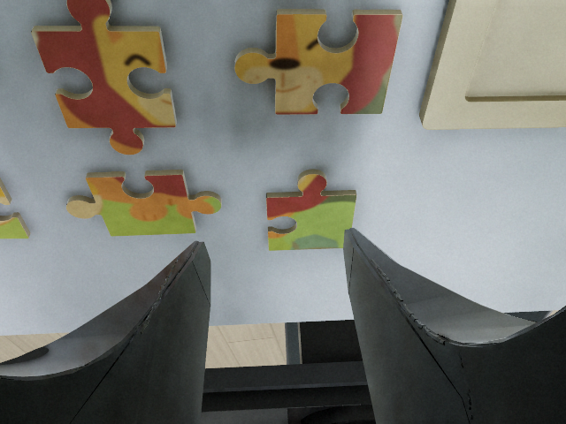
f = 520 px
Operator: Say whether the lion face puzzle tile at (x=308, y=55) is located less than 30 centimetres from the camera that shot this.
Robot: Yes.
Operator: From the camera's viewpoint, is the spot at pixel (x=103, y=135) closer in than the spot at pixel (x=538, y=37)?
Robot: No.
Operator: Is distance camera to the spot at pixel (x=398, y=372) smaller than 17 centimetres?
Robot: Yes.
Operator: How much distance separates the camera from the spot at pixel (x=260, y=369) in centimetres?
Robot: 30 centimetres.
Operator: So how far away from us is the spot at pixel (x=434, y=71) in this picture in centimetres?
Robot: 13 centimetres.
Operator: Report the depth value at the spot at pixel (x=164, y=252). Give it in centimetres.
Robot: 20 centimetres.
